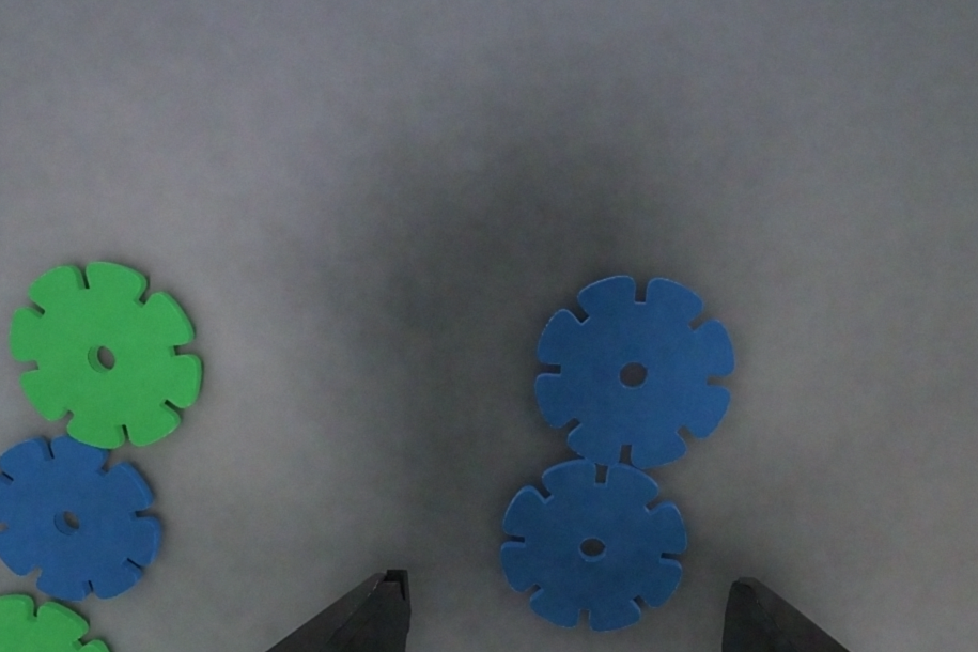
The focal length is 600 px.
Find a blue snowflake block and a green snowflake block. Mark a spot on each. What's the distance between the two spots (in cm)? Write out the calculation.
Blue snowflake block: pixel (539, 517), depth ≈ 10.6 cm
Green snowflake block: pixel (87, 386), depth ≈ 10.5 cm
Difference across the image ≈ 8.3 cm
Depth difference = 10.6 − 10.5 = 0.1 cm
Distance = √(difference across the image² + depth difference²) = √(8.3² + 0.1²) = 8.3 cm
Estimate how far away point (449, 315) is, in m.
0.101
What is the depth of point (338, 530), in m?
0.111
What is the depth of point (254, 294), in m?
0.102
